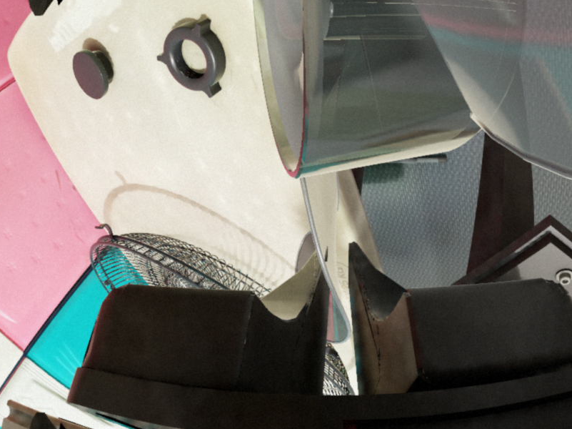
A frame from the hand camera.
Determine the axial distance between the fingertips and the dark round cap. Give it in cm. Digits only.
19.6
sideways move needed to align with the dark round cap? Give it in cm. Digits only. Count left as positive.
+23.5
Quick one: lateral offset from the jaws to the black ring nut? Give it in cm. Digits only. Positive means left.
+8.6
Would moving the gripper 30cm in its pointing direction leave it still before the black ring nut?
no
